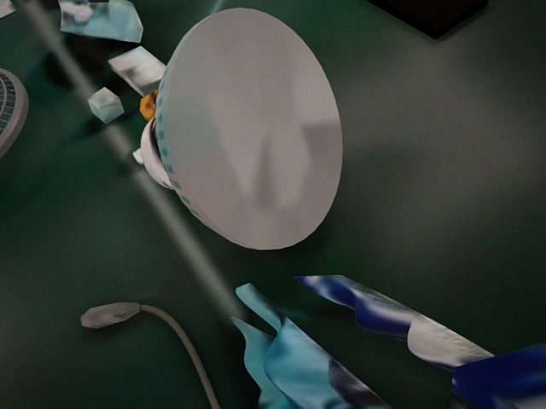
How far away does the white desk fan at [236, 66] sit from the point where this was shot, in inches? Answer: 21.3 inches.
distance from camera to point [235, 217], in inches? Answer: 20.7 inches.
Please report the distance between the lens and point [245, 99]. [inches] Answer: 21.4 inches.
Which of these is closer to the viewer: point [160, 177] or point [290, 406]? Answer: Point [290, 406].
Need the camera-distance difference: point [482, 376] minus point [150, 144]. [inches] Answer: -4.7 inches.
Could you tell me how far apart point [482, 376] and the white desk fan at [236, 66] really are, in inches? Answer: 12.1 inches.
